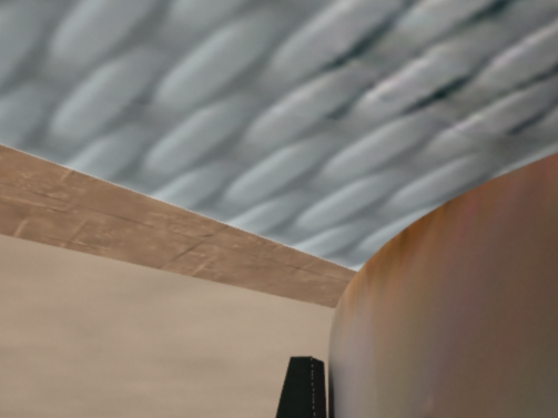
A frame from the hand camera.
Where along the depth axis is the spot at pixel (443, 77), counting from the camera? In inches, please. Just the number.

5.0

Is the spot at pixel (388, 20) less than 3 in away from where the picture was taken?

Nope

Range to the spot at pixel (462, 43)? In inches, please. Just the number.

4.7

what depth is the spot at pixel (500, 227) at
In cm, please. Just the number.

7.1

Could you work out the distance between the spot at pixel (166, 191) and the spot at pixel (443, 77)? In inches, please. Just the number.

2.2

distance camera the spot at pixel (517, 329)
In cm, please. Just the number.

6.5

